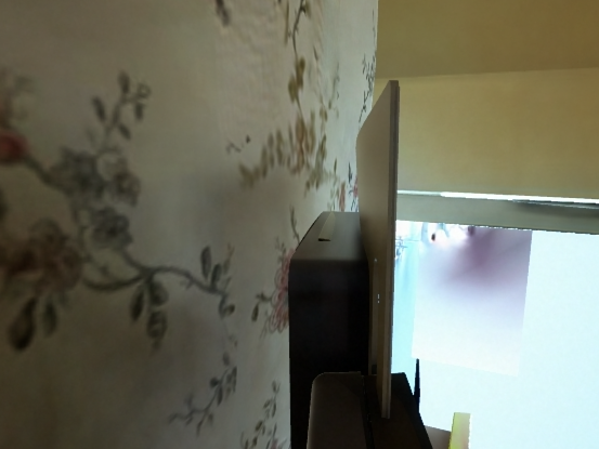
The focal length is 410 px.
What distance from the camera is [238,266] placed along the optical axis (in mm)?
159

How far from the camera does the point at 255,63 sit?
0.163 m

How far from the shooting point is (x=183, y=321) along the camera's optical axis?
0.134m

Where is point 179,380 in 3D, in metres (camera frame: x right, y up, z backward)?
(-0.038, -0.050, -0.133)

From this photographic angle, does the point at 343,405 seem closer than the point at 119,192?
Yes

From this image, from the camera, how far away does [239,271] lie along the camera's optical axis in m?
0.160

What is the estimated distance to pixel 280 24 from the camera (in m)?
0.177

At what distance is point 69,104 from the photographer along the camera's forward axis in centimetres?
10.0

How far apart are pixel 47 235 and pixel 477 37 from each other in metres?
0.490

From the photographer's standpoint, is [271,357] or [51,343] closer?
[51,343]

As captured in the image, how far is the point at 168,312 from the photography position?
127 millimetres

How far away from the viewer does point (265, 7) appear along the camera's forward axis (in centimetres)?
16.8

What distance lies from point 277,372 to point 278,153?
10.4cm

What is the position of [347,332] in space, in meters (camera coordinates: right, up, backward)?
(0.008, -0.019, -0.070)

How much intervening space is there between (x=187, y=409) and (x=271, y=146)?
4.13 inches

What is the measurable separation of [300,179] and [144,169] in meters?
0.093

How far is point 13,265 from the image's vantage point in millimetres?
89

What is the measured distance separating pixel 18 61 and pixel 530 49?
0.485 m

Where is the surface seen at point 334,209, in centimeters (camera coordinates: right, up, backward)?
(2.2, 0.9, -25.5)

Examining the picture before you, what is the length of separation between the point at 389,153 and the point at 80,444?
10.6 cm

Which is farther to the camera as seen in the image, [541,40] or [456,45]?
[456,45]

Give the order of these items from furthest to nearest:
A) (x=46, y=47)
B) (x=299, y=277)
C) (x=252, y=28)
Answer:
(x=252, y=28)
(x=46, y=47)
(x=299, y=277)

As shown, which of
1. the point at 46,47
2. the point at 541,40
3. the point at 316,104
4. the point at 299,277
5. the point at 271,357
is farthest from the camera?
the point at 541,40
